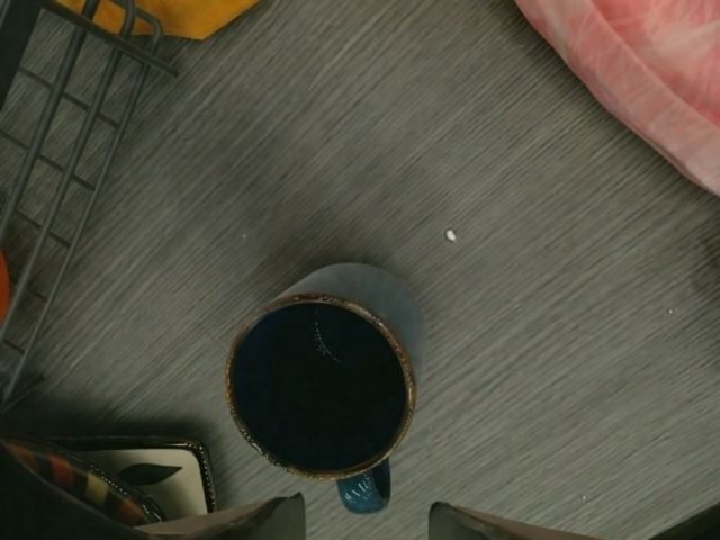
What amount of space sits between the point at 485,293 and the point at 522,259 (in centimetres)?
2.2

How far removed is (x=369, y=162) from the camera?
0.789ft

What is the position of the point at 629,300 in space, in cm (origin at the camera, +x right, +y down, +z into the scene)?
(11.5, 1.3, 23.1)

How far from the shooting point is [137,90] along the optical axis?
227 mm

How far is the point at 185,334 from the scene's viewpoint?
271 millimetres

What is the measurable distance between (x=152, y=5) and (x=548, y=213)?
18.8 centimetres

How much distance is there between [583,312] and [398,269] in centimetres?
8.3

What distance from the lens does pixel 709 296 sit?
0.738 feet

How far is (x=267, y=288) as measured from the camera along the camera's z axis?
0.259 metres

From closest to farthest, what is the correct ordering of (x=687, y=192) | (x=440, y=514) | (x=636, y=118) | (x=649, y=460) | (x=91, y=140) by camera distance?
(x=440, y=514)
(x=636, y=118)
(x=687, y=192)
(x=649, y=460)
(x=91, y=140)

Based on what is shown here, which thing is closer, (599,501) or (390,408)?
(390,408)

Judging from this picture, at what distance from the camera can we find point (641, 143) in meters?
0.220

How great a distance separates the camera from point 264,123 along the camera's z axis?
246 millimetres

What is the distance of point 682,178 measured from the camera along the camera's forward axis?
0.719 feet

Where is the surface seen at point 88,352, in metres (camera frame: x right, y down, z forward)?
(-0.143, 0.043, 0.283)

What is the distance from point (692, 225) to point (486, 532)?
20.5cm

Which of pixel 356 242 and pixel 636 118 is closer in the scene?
pixel 636 118
